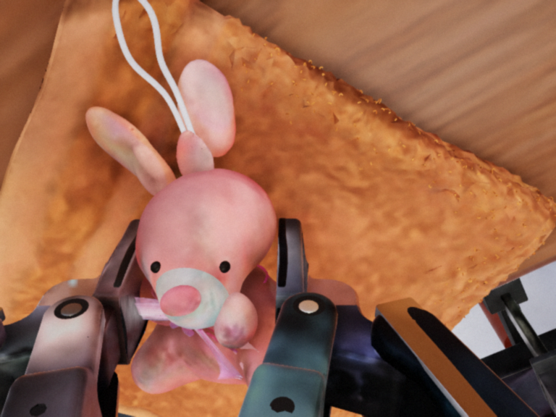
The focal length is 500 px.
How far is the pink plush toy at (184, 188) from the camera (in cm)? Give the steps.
True span ≈ 9.6 cm
Opposite edges: (152, 8), (219, 382)
Span in pixels = √((219 − 152)² + (382 − 8)²) = 380 px
Distance = focal length × true span / span in pixels = 500 × 9.6 / 380 = 12.6 cm
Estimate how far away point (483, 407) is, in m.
0.080
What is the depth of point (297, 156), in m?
0.155
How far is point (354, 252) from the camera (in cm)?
17.3
